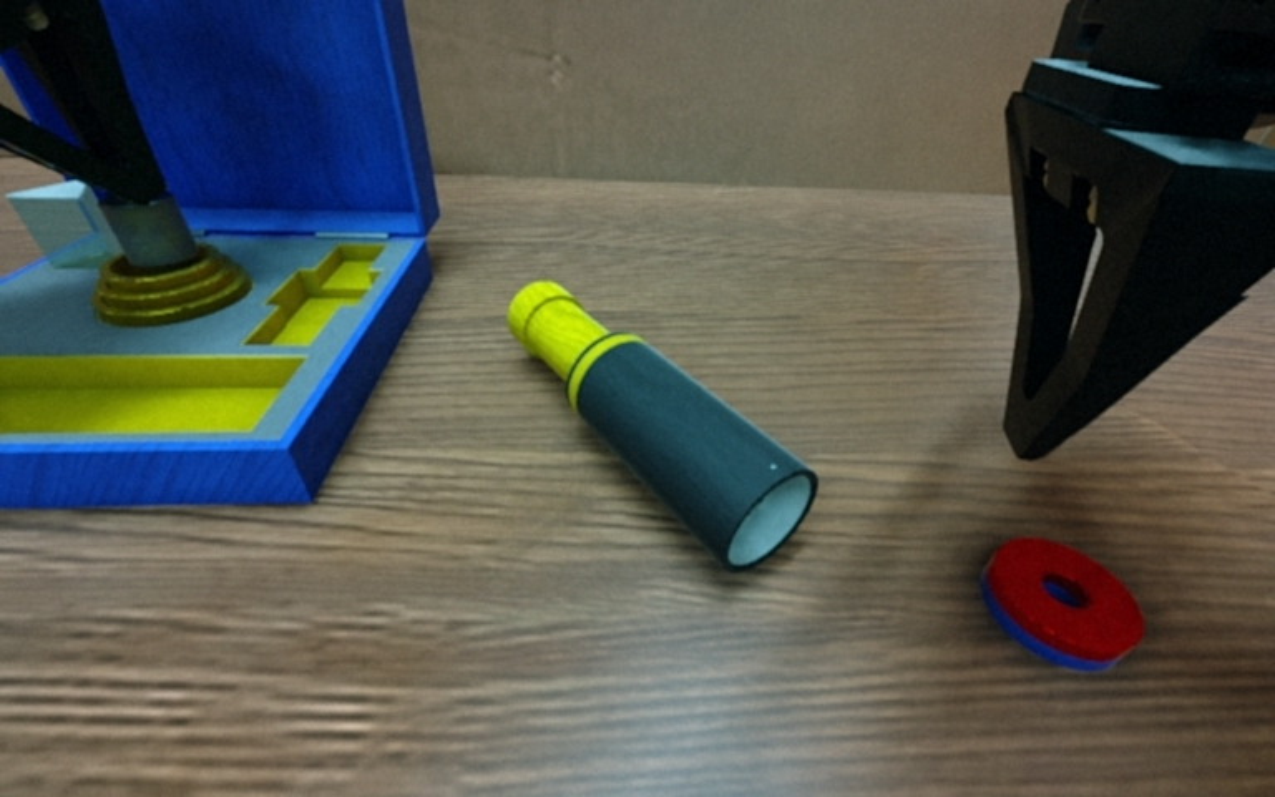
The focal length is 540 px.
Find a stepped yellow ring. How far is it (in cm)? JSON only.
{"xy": [186, 309], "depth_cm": 23.1}
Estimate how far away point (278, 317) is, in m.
0.246
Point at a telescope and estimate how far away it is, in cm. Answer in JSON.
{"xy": [739, 503], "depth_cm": 15.1}
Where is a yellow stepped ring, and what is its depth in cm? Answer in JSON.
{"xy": [128, 304], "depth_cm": 22.7}
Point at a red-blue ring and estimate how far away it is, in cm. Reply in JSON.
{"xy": [1104, 608], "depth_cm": 15.6}
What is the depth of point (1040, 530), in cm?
19.3
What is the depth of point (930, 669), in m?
0.151
